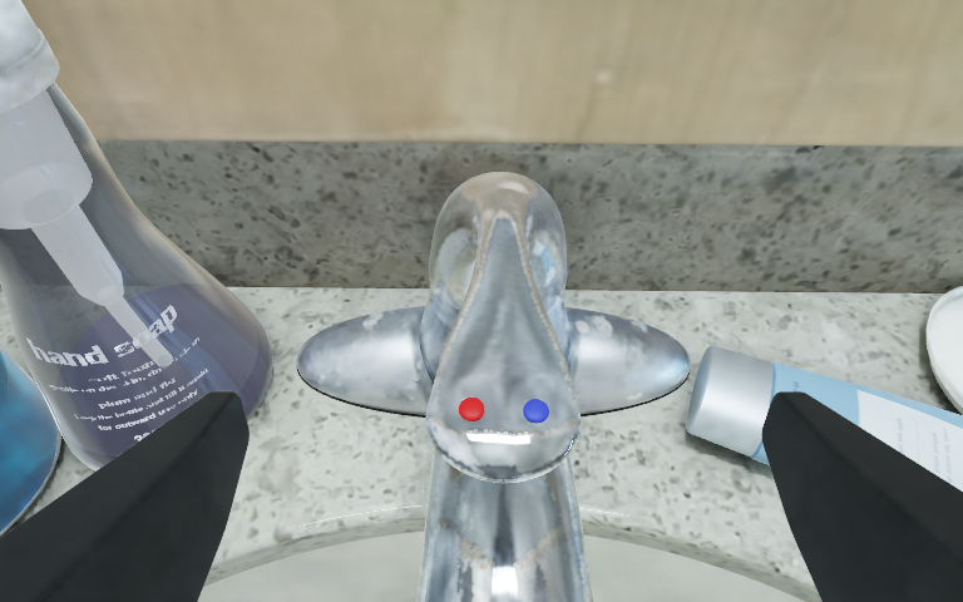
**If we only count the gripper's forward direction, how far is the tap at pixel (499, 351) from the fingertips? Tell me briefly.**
Still 0.8 centimetres.

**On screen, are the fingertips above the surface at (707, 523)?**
Yes.

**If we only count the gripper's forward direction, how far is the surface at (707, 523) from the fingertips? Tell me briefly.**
Still 6.1 centimetres.

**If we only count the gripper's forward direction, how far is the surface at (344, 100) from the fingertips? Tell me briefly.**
Still 13.3 centimetres.

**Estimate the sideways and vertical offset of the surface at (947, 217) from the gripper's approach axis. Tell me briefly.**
It's 18.4 centimetres to the right and 2.9 centimetres down.

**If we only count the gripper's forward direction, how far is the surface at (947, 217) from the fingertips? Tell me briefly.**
Still 14.8 centimetres.

